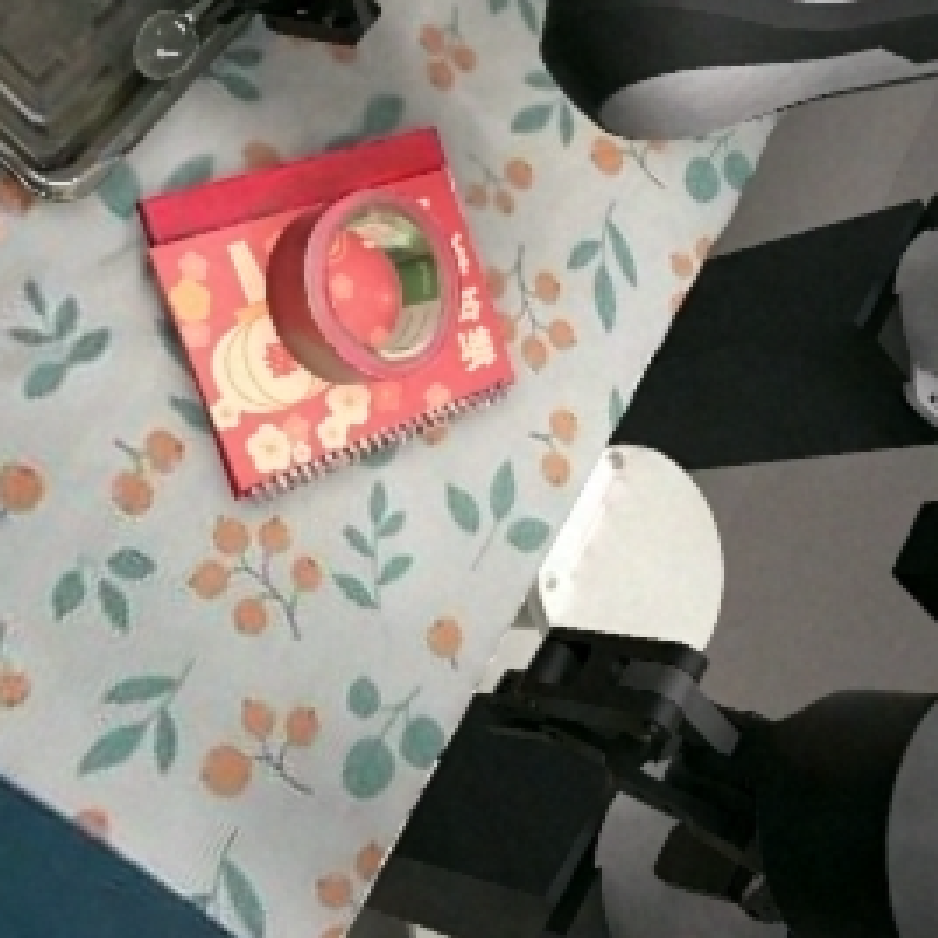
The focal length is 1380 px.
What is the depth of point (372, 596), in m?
0.806
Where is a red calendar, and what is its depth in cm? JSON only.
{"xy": [215, 278], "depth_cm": 76.3}
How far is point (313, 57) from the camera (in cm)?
83.4
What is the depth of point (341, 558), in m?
0.799
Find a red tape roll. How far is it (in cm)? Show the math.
Position in the image: (323, 337)
Endpoints: (266, 287), (462, 287)
Apparent size = 462 − 266 = 196 px
True size ≈ 11.3 cm
Distance from the camera = focal length × true size ÷ apparent size = 1380 × 11.3 ÷ 196 = 79.6 cm
